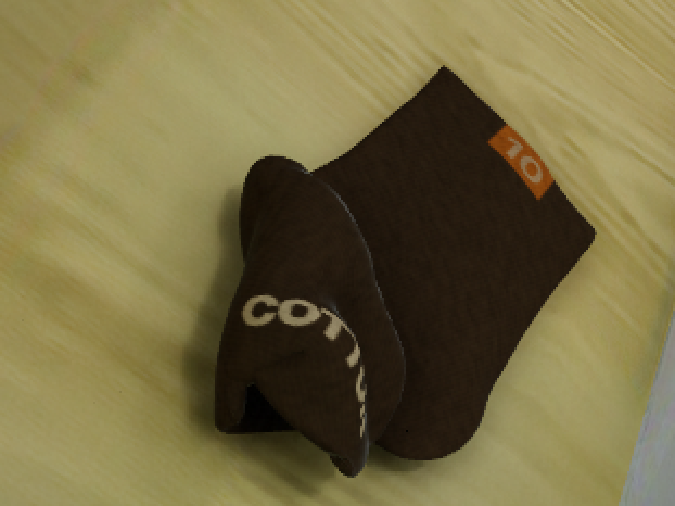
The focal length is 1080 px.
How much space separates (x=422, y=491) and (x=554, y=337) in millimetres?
79

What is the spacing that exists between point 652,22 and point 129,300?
0.273 meters

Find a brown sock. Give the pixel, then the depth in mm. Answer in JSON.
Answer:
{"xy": [387, 268], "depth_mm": 335}

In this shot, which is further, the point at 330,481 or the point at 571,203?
the point at 571,203

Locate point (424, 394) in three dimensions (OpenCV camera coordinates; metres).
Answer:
(0.026, 0.042, 0.319)

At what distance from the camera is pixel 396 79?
37.5 centimetres

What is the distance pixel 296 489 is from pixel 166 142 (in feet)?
0.354

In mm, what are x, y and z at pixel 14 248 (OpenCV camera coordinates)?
(-84, -1, 291)

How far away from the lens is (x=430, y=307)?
1.090ft

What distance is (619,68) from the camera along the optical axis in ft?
1.426

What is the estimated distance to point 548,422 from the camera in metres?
0.351

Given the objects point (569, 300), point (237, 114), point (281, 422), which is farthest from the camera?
point (569, 300)

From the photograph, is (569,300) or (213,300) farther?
(569,300)

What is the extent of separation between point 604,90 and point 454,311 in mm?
142

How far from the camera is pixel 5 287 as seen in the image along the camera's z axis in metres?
0.286

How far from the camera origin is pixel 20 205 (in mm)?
296

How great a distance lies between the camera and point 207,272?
0.314m

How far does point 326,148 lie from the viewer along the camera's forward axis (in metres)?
0.350
